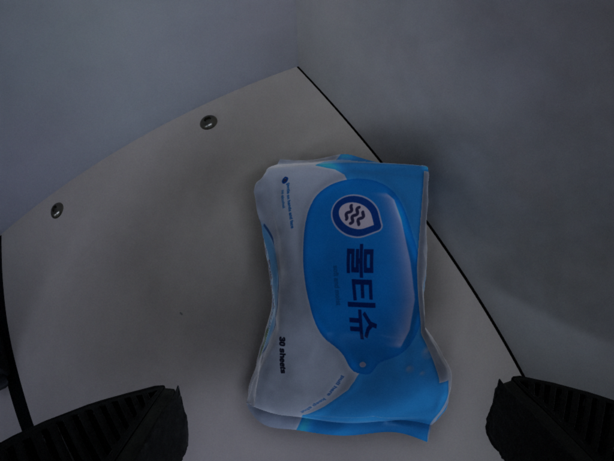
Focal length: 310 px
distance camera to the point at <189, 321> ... 6 in.
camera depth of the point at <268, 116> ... 8 in.
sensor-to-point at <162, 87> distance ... 7 in.
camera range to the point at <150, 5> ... 5 in.
